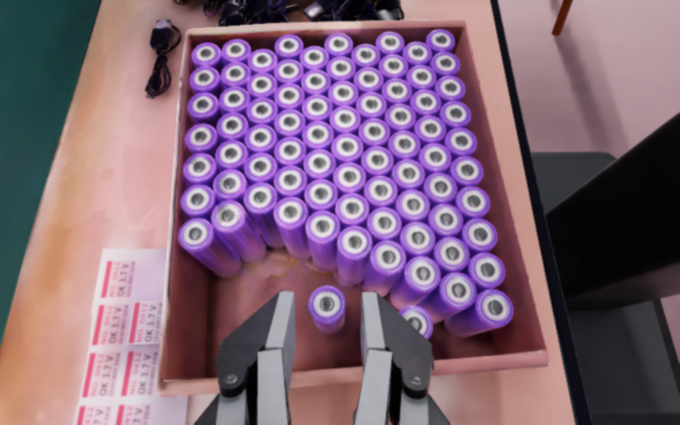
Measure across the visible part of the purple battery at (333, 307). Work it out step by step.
Physical size ≈ 1.7 cm
Edge pixels: (312, 318), (345, 301)
Apparent size = √((345 − 312)² + (318 − 301)²) = 37 px
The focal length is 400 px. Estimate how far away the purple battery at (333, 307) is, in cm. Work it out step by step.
Depth = focal length × physical size / apparent size = 400 × 1.7 / 37 = 18.4 cm
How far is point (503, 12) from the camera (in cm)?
134.5
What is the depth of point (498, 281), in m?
0.197
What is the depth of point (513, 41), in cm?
130.0
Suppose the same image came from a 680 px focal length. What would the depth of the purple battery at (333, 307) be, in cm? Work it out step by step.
Depth = focal length × physical size / apparent size = 680 × 1.7 / 37 = 31.2 cm
